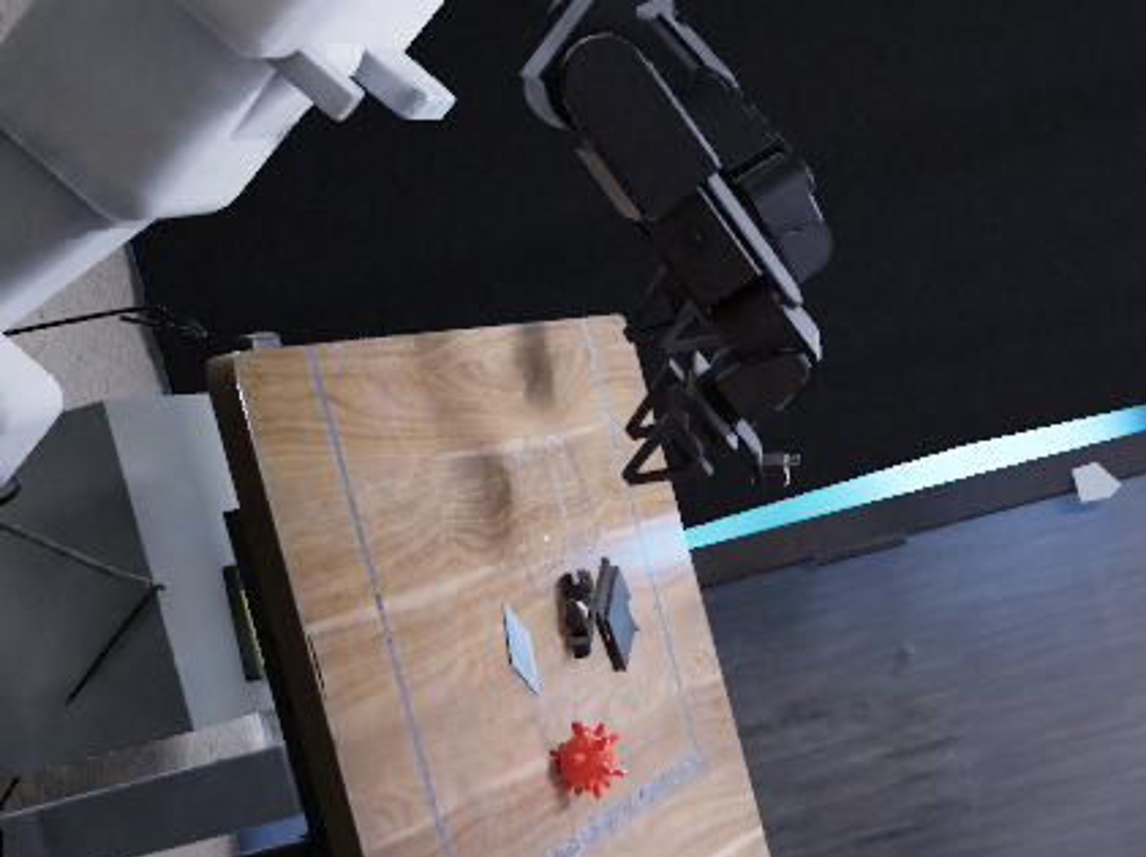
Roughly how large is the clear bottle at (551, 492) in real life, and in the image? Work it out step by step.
True span ≈ 14.4 cm
Edge pixels: (530, 438), (585, 576)
Span in pixels = √((585 − 530)² + (576 − 438)²) = 149 px
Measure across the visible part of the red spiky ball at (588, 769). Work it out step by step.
True span ≈ 7.0 cm
Edge pixels: (578, 721), (595, 796)
Span in pixels = √((595 − 578)² + (796 − 721)²) = 77 px
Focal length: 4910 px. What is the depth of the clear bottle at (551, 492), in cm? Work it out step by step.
Depth = focal length × true span / span in pixels = 4910 × 14.4 / 149 = 474.5 cm
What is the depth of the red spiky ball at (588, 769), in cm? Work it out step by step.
Depth = focal length × true span / span in pixels = 4910 × 7.0 / 77 = 446.4 cm
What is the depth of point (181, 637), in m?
5.429
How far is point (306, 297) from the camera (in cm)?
642.6
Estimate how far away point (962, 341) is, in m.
6.289
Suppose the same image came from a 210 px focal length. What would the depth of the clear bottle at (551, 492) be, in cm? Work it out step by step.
Depth = focal length × true span / span in pixels = 210 × 14.4 / 149 = 20.3 cm
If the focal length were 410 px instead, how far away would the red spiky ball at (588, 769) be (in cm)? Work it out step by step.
Depth = focal length × true span / span in pixels = 410 × 7.0 / 77 = 37.3 cm
